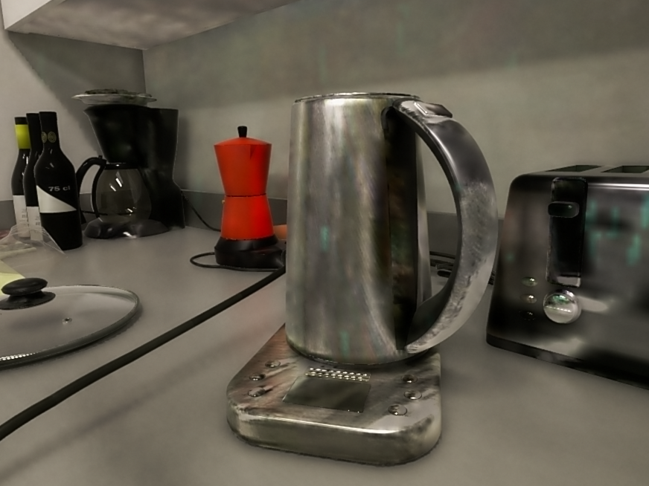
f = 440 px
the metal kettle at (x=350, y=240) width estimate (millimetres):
177
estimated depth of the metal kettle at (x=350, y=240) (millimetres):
361
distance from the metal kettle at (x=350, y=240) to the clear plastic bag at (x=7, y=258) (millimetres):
715
